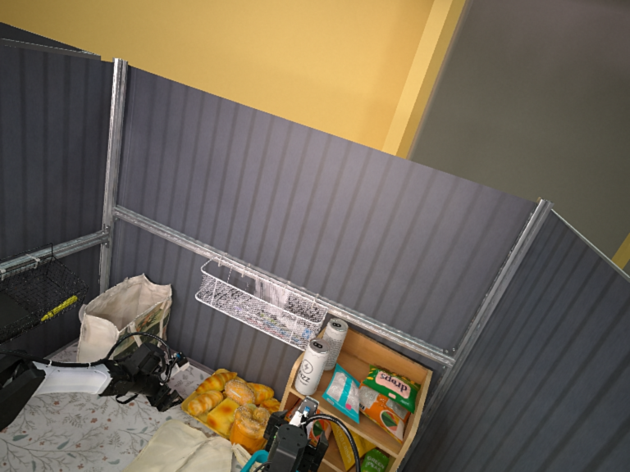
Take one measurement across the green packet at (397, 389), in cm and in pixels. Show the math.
Real size ≈ 13.4 cm
Edge pixels: (368, 376), (415, 398)
Size in pixels = √((415 − 368)² + (398 − 376)²) = 52 px
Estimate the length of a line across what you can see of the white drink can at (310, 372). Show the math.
Real size ≈ 15.0 cm
Edge pixels: (303, 394), (322, 338)
Size in pixels = √((322 − 303)² + (394 − 338)²) = 59 px
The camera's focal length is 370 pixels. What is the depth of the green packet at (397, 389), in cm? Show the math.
Distance from the camera = focal length × real size / size in pixels = 370 × 13.4 / 52 = 95.3 cm
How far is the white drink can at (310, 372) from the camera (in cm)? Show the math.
Distance from the camera = focal length × real size / size in pixels = 370 × 15.0 / 59 = 94.1 cm
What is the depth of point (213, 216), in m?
1.182
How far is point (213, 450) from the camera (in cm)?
105.3
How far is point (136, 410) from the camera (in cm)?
113.9
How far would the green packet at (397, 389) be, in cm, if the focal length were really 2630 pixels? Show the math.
Distance from the camera = focal length × real size / size in pixels = 2630 × 13.4 / 52 = 677.7 cm
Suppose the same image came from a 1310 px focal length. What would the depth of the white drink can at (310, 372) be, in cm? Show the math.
Distance from the camera = focal length × real size / size in pixels = 1310 × 15.0 / 59 = 333.1 cm
